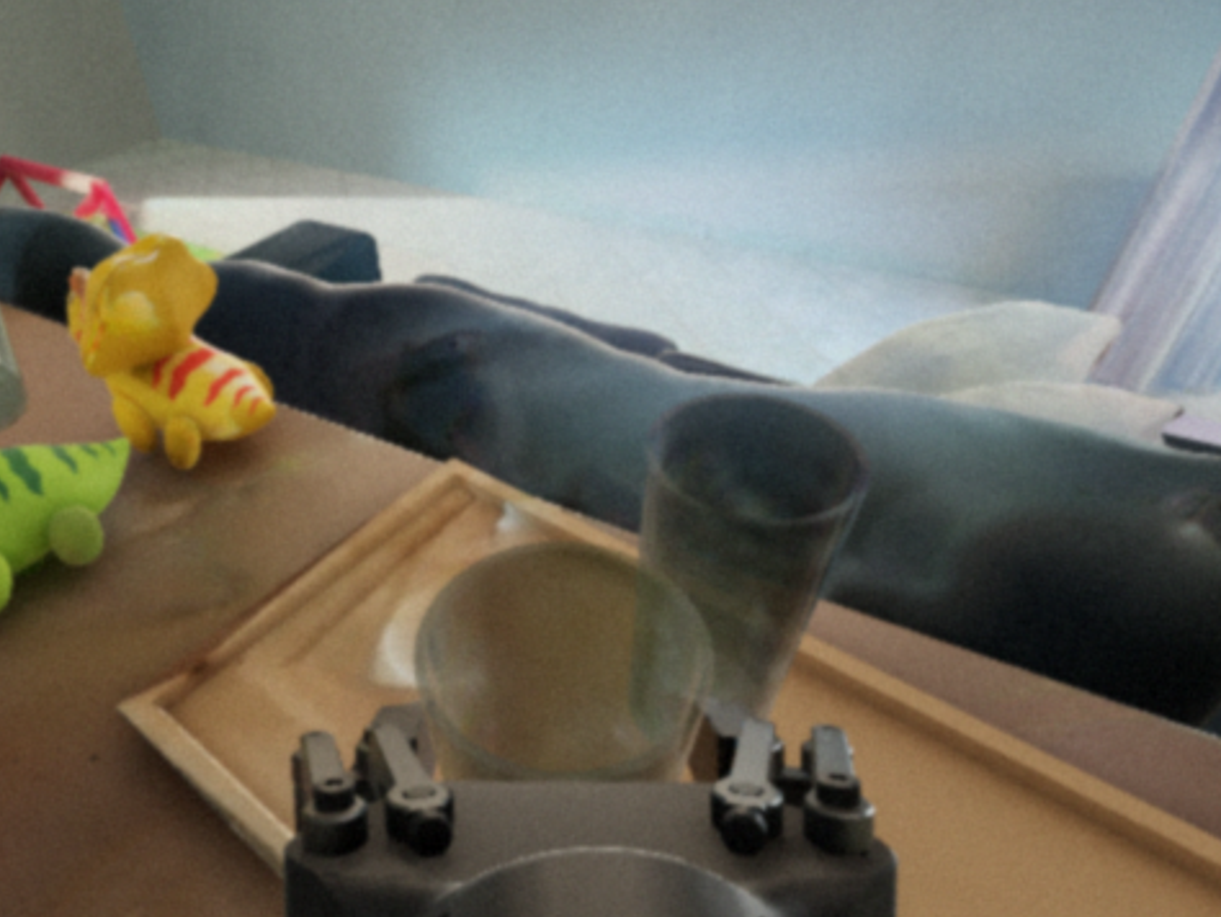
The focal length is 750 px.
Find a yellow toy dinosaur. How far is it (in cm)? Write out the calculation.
Location: (106, 302)
Endpoints: (116, 252), (209, 439)
Size in pixels = √((209 - 116)² + (439 - 252)²) = 209 px
Physical size ≈ 11.8 cm
Distance = focal length · physical size / size in pixels = 750 · 11.8 / 209 = 42.3 cm
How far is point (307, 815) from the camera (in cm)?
11.4
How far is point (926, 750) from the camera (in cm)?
31.9
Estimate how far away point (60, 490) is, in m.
0.406
